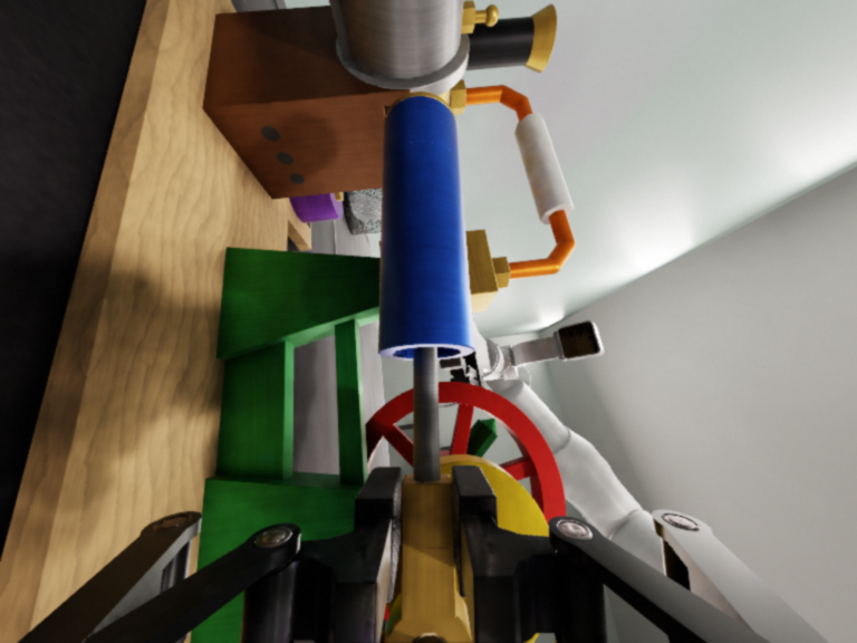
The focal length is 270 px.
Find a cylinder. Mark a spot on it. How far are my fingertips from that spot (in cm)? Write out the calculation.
Where the fingertips would meet: pixel (427, 503), depth ≈ 6.9 cm
Cylinder: pixel (419, 135), depth ≈ 8.5 cm
Ahead = object depth − fingertip depth = 8.5 − 6.9 = 1.6 cm
Right of the fingertips ≈ -0.3 cm
Down from the fingertips ≈ -10.5 cm
Total distance = √(ahead² + right² + down²) = √(1.6² + (-0.3)² + (-10.5)²) = 10.6 cm
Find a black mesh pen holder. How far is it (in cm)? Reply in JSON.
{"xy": [352, 223], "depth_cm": 43.9}
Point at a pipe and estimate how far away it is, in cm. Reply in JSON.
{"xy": [539, 163], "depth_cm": 13.9}
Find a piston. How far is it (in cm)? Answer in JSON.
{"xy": [422, 533], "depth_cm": 6.2}
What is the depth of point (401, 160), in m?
0.084
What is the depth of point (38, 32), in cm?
7.5
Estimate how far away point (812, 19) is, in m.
0.622
